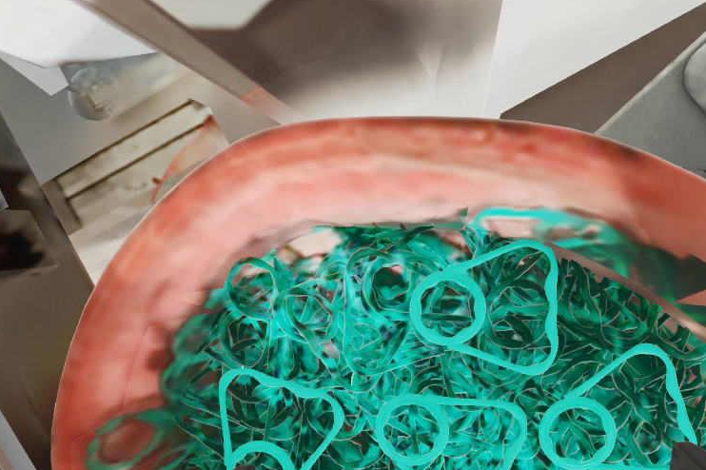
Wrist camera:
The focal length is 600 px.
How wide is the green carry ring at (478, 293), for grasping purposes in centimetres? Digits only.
5.7
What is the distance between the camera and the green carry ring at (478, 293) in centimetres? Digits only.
25.5
